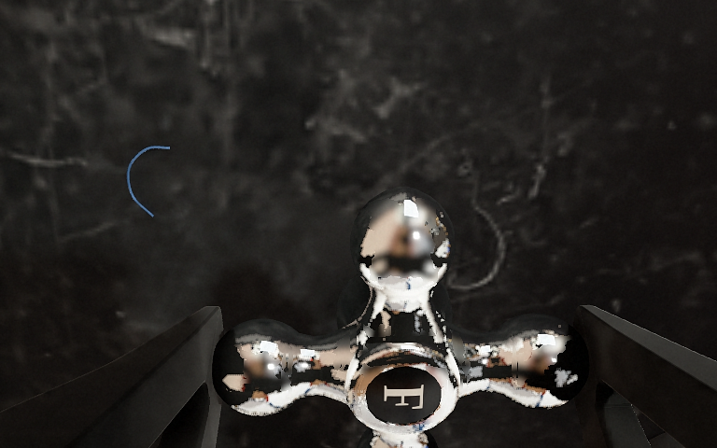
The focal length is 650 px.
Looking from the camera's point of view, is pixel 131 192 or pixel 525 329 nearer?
pixel 525 329

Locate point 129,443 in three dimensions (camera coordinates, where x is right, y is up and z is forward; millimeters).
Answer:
(-27, -26, 76)

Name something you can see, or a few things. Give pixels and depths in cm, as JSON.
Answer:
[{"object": "chrome cross handle", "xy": [404, 371], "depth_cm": 10.7}]

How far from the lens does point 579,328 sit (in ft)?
0.387

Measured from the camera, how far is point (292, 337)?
0.372 feet

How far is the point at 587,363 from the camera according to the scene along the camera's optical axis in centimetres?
11.2

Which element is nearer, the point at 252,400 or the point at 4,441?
the point at 4,441

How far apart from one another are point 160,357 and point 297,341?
0.030 meters

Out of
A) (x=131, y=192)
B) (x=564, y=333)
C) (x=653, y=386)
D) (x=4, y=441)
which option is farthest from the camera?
(x=131, y=192)

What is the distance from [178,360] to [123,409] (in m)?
0.019

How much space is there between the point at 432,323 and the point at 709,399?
0.043 metres

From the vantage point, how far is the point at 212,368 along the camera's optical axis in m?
0.112

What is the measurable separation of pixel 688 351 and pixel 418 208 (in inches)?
1.68

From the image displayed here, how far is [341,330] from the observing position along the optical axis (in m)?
0.115

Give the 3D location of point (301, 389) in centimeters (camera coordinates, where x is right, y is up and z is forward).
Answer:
(-1.0, -2.8, 11.2)

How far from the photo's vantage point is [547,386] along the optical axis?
109 mm

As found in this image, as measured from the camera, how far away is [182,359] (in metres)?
0.095

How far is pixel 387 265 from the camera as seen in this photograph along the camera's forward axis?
98 millimetres
